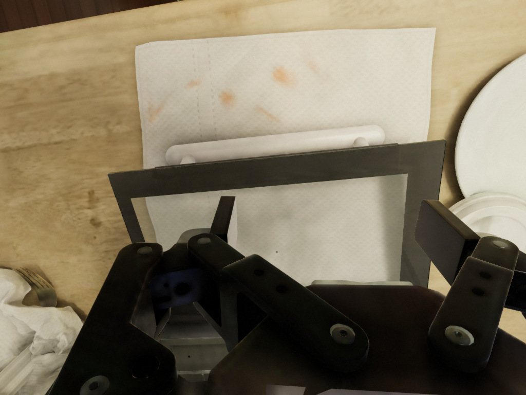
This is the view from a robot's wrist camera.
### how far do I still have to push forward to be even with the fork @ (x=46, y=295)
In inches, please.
6.0 inches

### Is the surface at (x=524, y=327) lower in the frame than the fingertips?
yes

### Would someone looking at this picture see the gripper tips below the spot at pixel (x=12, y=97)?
yes

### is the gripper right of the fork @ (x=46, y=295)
yes

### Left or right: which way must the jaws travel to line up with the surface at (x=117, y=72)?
left

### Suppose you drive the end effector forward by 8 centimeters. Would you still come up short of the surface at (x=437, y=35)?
yes

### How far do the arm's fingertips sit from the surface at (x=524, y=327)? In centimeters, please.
34.9 centimeters

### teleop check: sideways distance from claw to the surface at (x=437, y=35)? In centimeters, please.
12.1 centimeters right

